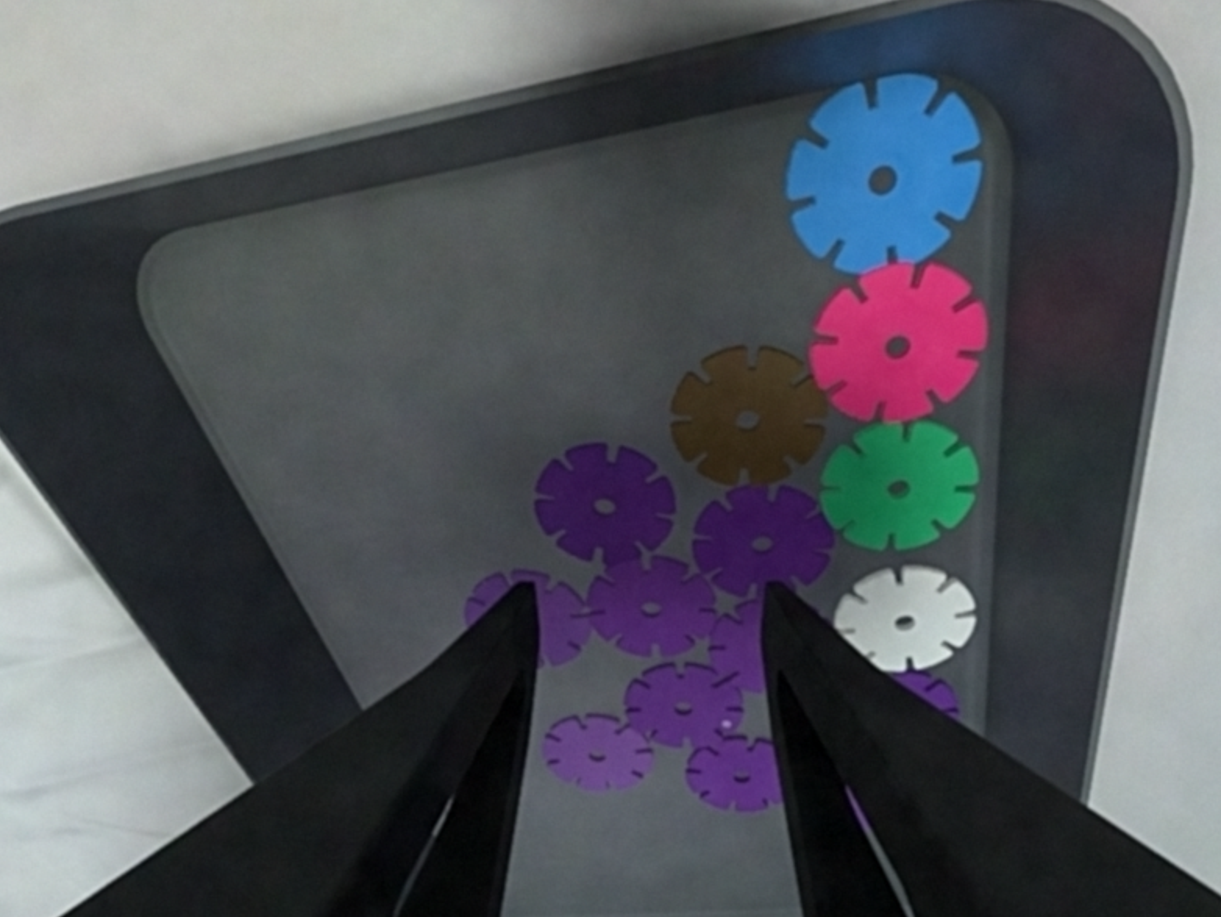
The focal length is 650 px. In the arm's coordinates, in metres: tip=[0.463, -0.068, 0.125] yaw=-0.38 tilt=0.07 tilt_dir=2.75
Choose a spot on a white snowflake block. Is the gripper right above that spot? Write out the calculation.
White snowflake block: at (917, 595)
Spot straight below the gripper: (659, 503)
Error right in the image ≈ 0.061 m
Error up in the image ≈ -0.023 m
Image right, in the arm's axes = (cos(yaw), sin(yaw)) = (cos(-0.38), sin(-0.38)) = (0.929, -0.371)
Image up, in the arm's axes = (-sin(yaw), cos(yaw)) = (0.371, 0.929)
Move = error right × image right + error up × image up = 0.061 × (0.929, -0.371) + (-0.023) × (0.371, 0.929) = (0.048, -0.044) m
Goal = tip + move = (0.463, -0.068) + (0.048, -0.044) = (0.511, -0.112) m
Length of the move = √(0.048² + (-0.044)²) = 0.065 m
Lined up (within 0.02 m)? 0.065 ≥ 0.02, so no
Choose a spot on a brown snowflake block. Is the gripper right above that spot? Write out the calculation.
Brown snowflake block: at (778, 435)
Spot straight below the gripper: (659, 503)
Error right in the image ≈ 0.025 m
Error up in the image ≈ 0.019 m
Image right, in the arm's axes = (cos(yaw), sin(yaw)) = (cos(-0.38), sin(-0.38)) = (0.929, -0.371)
Image up, in the arm's axes = (-sin(yaw), cos(yaw)) = (0.371, 0.929)
Move = error right × image right + error up × image up = 0.025 × (0.929, -0.371) + 0.019 × (0.371, 0.929) = (0.030, 0.008) m
Goal = tip + move = (0.463, -0.068) + (0.030, 0.008) = (0.493, -0.060) m
Length of the move = √(0.030² + 0.008²) = 0.031 m
Lined up (within 0.02 m)? 0.031 ≥ 0.02, so no
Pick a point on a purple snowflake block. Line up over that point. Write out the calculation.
Purple snowflake block: at (753, 511)
Spot straight below the gripper: (659, 503)
Error right in the image ≈ 0.021 m
Error up in the image ≈ 0.000 m
Image right, in the arm's axes = (cos(yaw), sin(yaw)) = (cos(-0.38), sin(-0.38)) = (0.929, -0.371)
Image up, in the arm's axes = (-sin(yaw), cos(yaw)) = (0.371, 0.929)
Move = error right × image right + error up × image up = 0.021 × (0.929, -0.371) + 0.000 × (0.371, 0.929) = (0.020, -0.008) m
Goal = tip + move = (0.463, -0.068) + (0.020, -0.008) = (0.483, -0.076) m
Length of the move = √(0.020² + (-0.008)²) = 0.022 m
Lined up already (within 0.02 m)? 0.022 ≥ 0.02, so no
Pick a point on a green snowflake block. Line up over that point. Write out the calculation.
Green snowflake block: at (886, 466)
Spot straight below the gripper: (659, 503)
Error right in the image ≈ 0.048 m
Error up in the image ≈ 0.013 m
Image right, in the arm's axes = (cos(yaw), sin(yaw)) = (cos(-0.38), sin(-0.38)) = (0.929, -0.371)
Image up, in the arm's axes = (-sin(yaw), cos(yaw)) = (0.371, 0.929)
Move = error right × image right + error up × image up = 0.048 × (0.929, -0.371) + 0.013 × (0.371, 0.929) = (0.049, -0.006) m
Goal = tip + move = (0.463, -0.068) + (0.049, -0.006) = (0.512, -0.074) m
Length of the move = √(0.049² + (-0.006)²) = 0.049 m
Lined up already (within 0.02 m)? 0.049 ≥ 0.02, so no
